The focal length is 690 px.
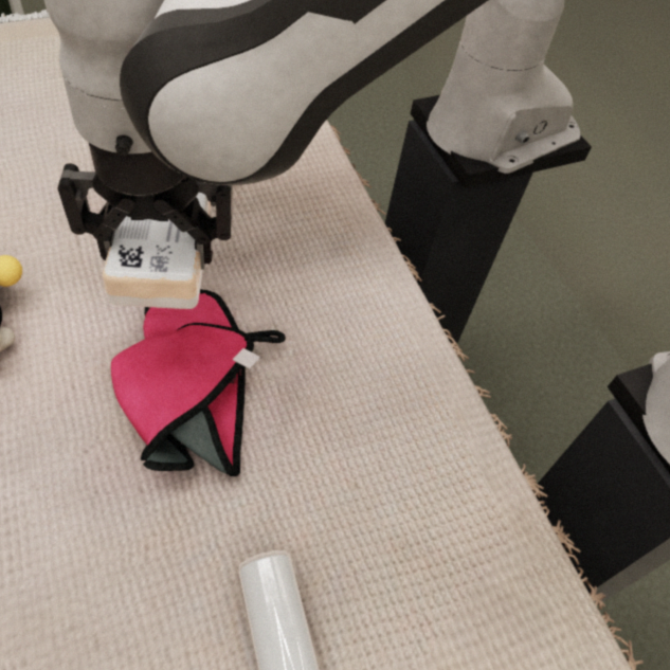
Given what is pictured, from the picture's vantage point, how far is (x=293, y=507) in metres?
0.660

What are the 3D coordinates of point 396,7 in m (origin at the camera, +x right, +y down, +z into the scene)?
(0.026, -0.139, 0.283)

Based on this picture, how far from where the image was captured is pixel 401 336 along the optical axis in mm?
782

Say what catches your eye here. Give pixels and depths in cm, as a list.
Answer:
- pink cloth [204, 396]: 67.3 cm

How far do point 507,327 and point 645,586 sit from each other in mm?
611

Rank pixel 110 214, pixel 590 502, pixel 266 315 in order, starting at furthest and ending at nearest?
pixel 590 502 → pixel 266 315 → pixel 110 214

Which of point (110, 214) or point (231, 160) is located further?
point (110, 214)

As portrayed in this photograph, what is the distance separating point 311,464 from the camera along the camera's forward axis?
2.250 feet

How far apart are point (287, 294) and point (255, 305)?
40 mm

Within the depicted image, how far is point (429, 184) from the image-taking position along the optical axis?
1.025 metres

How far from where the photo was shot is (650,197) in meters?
2.033

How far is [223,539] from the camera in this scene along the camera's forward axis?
63.6 cm

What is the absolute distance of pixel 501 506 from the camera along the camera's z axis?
685 millimetres

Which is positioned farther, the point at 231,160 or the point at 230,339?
the point at 230,339

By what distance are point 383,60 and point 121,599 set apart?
0.501 m

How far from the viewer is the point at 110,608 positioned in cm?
59.4

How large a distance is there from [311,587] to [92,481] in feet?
0.741

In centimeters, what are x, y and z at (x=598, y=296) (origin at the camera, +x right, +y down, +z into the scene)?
(66.9, -10.1, 179.9)
